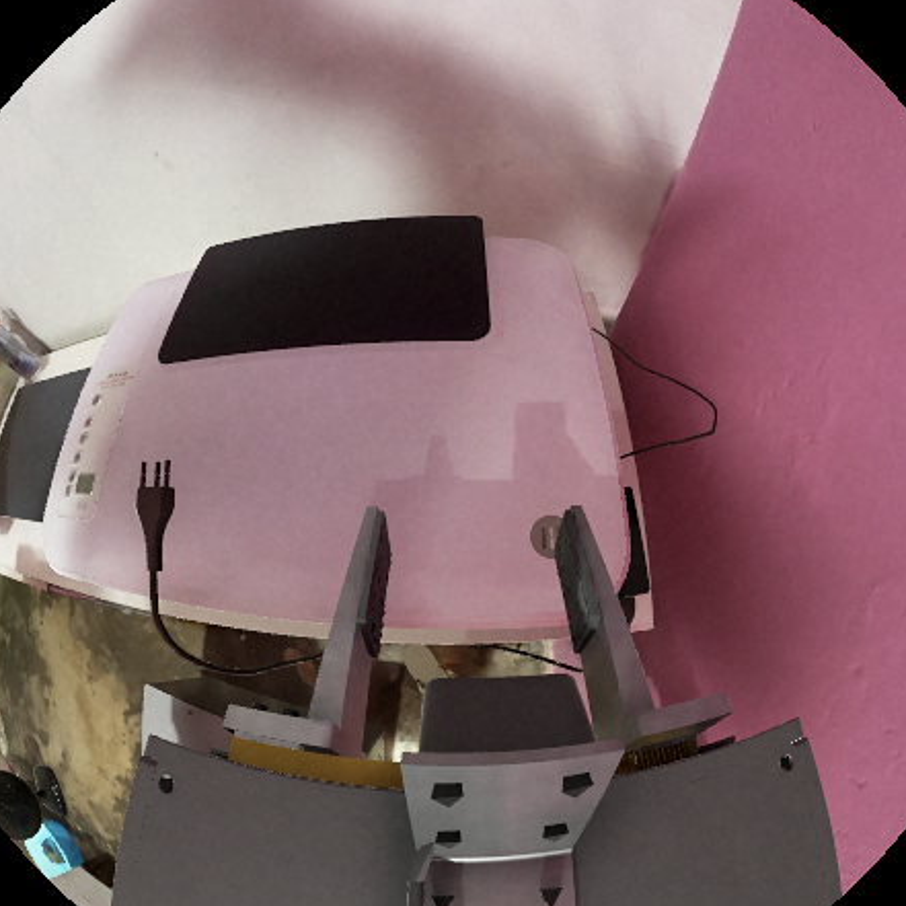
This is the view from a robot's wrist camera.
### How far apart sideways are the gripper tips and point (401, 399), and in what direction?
3.8 cm left.

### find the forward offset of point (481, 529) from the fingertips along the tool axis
4.1 cm.

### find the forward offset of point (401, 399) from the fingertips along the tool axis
10.7 cm.

